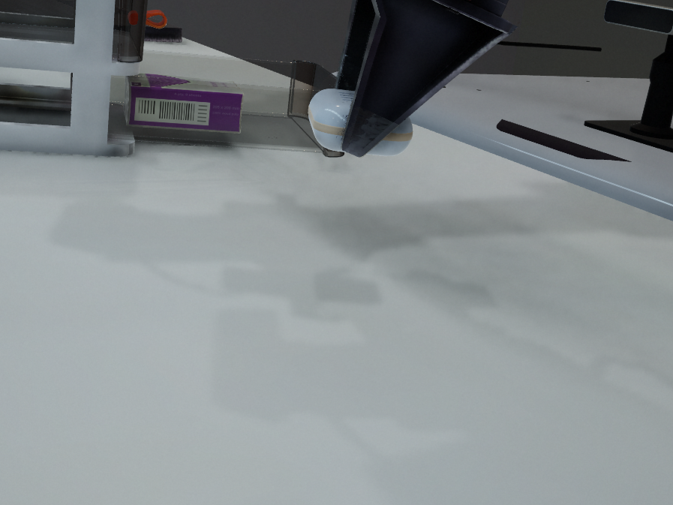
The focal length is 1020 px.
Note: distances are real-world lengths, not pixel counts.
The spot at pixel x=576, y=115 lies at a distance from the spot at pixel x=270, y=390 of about 72 cm.
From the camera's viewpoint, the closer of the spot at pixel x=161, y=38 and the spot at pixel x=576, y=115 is the spot at pixel x=576, y=115.
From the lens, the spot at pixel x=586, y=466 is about 32 cm away.
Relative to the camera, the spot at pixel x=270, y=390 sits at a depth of 35 cm.
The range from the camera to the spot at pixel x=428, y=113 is 95 cm.
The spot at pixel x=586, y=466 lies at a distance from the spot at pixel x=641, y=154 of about 56 cm.
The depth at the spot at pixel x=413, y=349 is 39 cm.
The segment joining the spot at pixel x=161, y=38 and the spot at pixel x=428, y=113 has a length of 36 cm.
